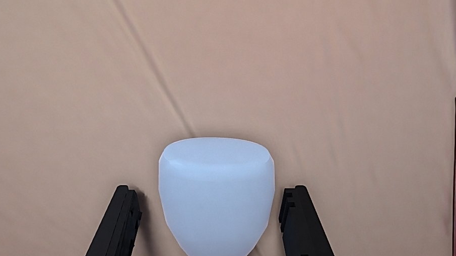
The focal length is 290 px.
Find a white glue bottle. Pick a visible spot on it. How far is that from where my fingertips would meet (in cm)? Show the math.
Where the fingertips would meet: pixel (211, 202), depth: about 10.2 cm
White glue bottle: pixel (228, 193), depth: about 8.2 cm
Ahead = object depth - fingertip depth = 8.2 - 10.2 = -2.0 cm
Right of the fingertips: about 0.5 cm
Down from the fingertips: about -0.6 cm
Total distance = sqrt(ahead^2 + right^2 + down^2) = sqrt((-2.0)^2 + 0.5^2 + (-0.6)^2) = 2.1 cm
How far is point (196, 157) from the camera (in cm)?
8.4
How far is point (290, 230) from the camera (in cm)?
8.8
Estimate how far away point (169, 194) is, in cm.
8.7
